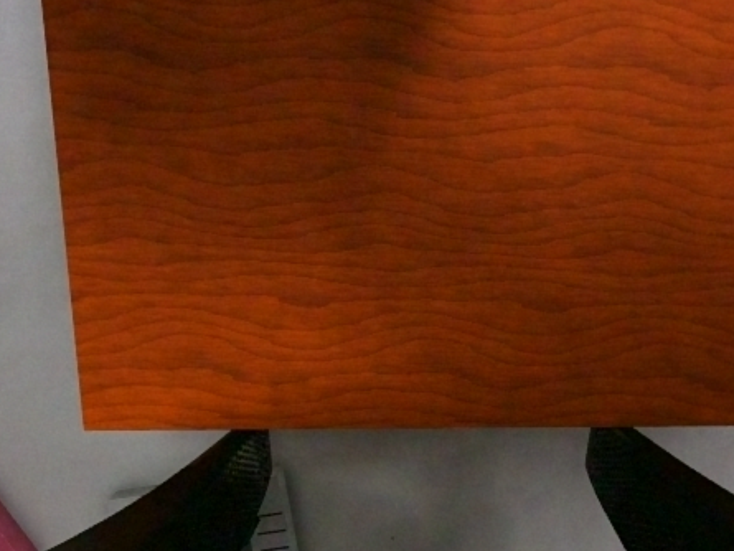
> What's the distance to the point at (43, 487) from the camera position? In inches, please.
About 8.3 inches.
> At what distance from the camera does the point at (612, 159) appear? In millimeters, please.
That's 92 millimeters.
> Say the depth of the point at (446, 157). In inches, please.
It's 3.8 inches away.
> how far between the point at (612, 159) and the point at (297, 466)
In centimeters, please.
I'd say 19.1 centimeters.
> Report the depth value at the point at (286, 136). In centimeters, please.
That's 9.9 centimeters.
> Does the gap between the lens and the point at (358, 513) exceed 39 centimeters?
nope
